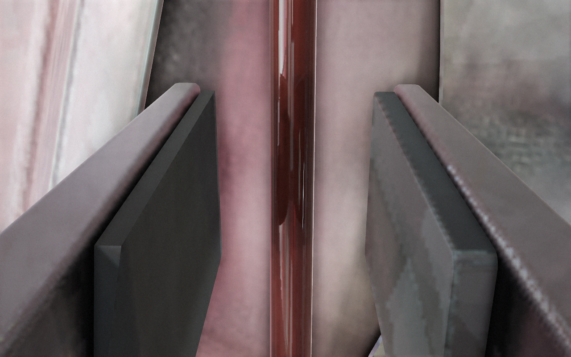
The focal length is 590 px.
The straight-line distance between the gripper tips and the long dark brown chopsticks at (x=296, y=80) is 16 millimeters.
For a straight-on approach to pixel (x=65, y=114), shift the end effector 40 millimeters to the left and 8 millimeters up.
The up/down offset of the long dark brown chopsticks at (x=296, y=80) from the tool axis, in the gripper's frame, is 14 millimeters up.
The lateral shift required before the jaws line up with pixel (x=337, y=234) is 8 millimeters to the right.
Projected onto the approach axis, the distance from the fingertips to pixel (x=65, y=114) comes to 9 millimeters.
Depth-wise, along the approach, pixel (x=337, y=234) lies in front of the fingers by 19 millimeters.
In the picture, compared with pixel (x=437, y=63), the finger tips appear lower.
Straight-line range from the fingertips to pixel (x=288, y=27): 24 millimeters.
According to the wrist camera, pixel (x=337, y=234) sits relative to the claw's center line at 20 millimeters down.
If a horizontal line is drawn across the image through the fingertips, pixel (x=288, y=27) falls above it.
